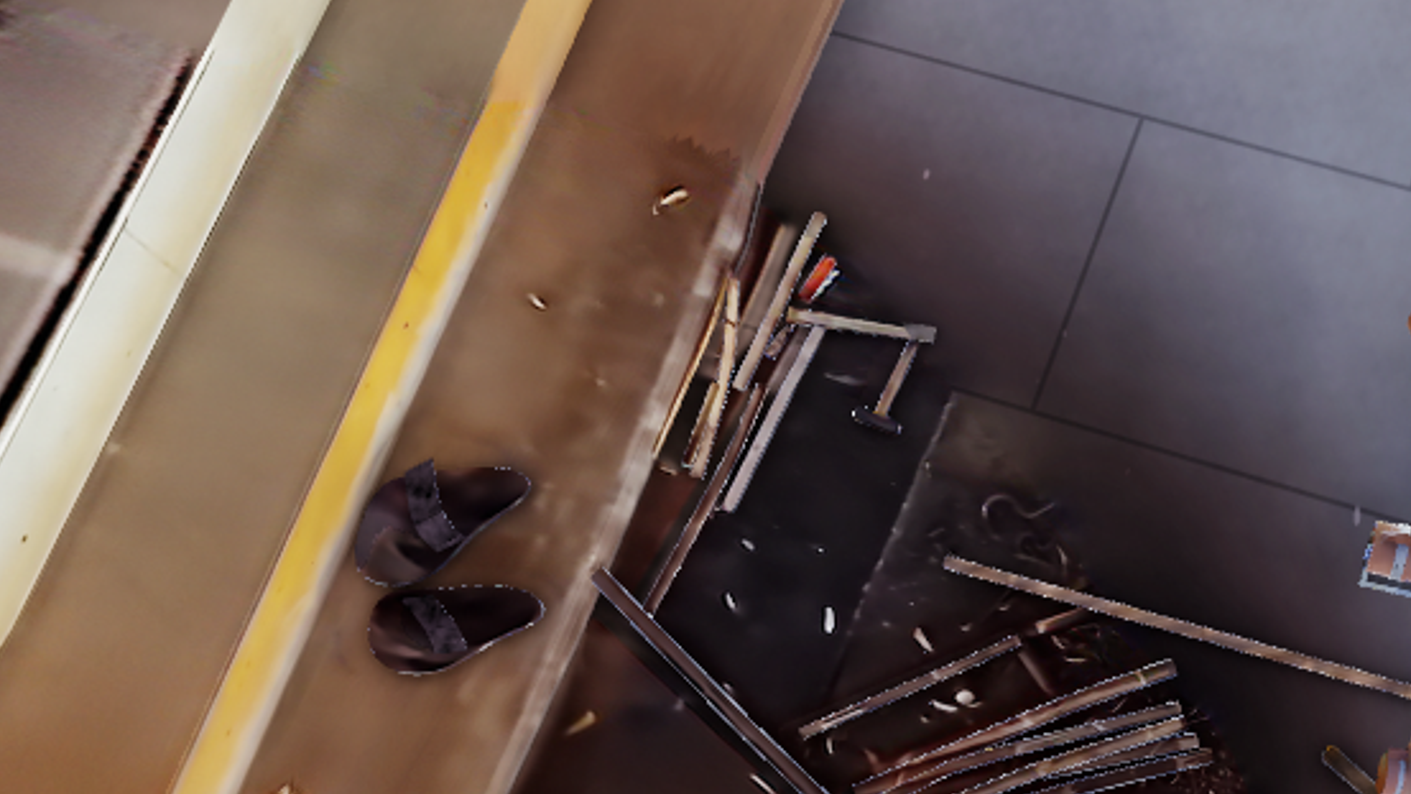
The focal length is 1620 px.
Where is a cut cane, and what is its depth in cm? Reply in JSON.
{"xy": [1044, 716], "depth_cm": 248.0}
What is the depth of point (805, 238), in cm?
273.5
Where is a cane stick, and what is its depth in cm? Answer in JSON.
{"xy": [1379, 685], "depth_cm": 247.8}
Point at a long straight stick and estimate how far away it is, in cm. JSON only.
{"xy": [702, 685], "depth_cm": 250.9}
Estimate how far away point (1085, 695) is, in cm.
248.6
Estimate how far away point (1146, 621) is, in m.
2.524
